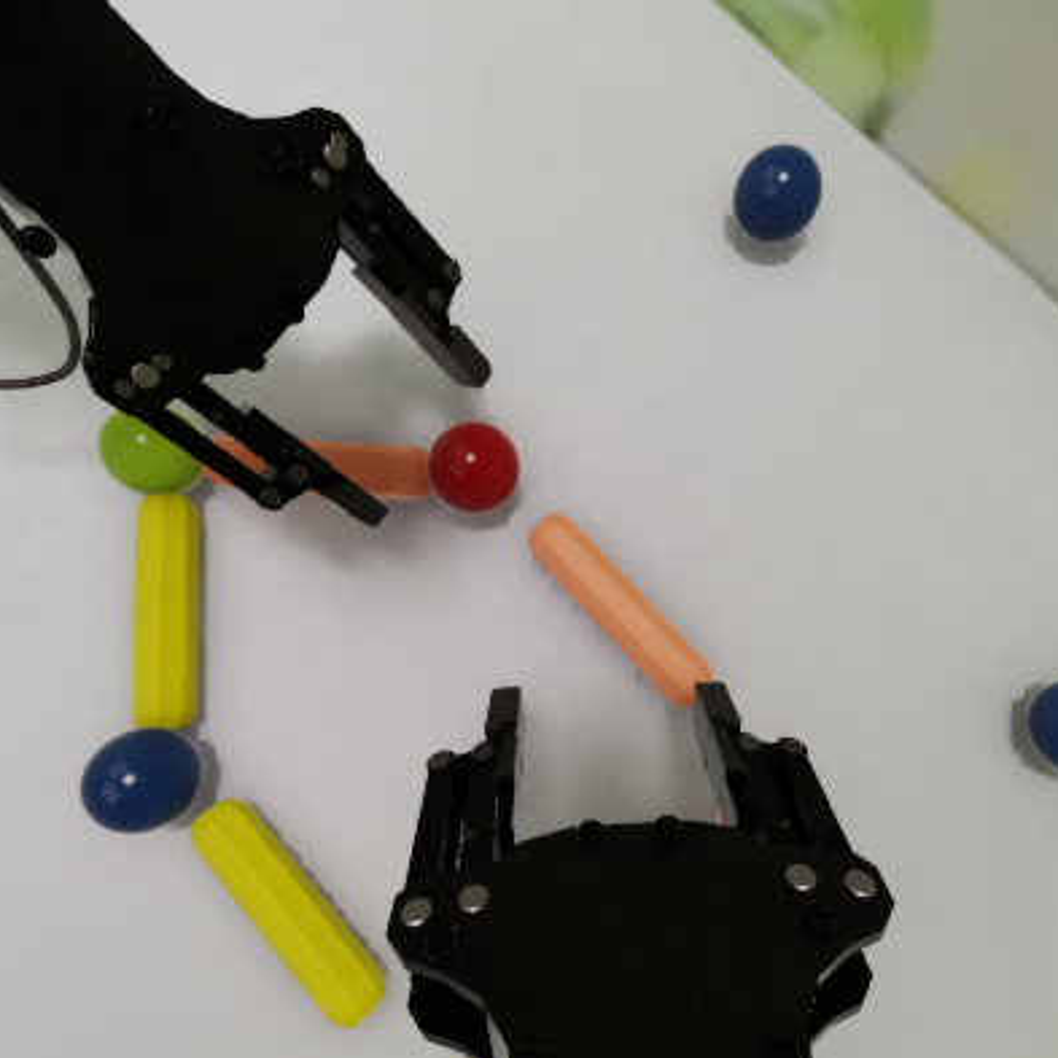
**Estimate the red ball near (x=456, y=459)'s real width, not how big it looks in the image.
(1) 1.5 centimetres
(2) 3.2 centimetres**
2

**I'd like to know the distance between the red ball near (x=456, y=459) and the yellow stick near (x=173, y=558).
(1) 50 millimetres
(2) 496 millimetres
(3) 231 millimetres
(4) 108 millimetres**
4

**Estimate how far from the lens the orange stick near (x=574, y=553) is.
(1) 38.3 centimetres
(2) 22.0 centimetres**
2

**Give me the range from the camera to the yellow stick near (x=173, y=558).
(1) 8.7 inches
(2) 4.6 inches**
1

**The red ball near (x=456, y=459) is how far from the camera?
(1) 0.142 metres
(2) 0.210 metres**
2

